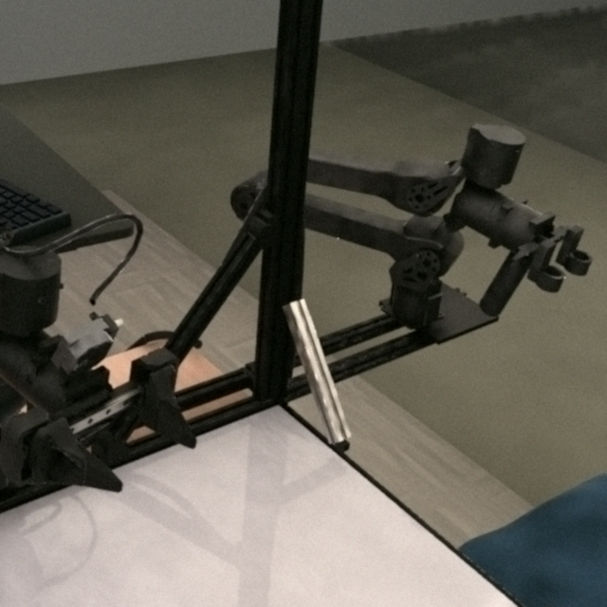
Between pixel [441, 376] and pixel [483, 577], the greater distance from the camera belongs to pixel [441, 376].
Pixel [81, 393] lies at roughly 87.2 cm from the camera.
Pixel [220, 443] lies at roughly 114.7 cm from the camera.
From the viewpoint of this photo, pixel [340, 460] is 113.8 cm away.
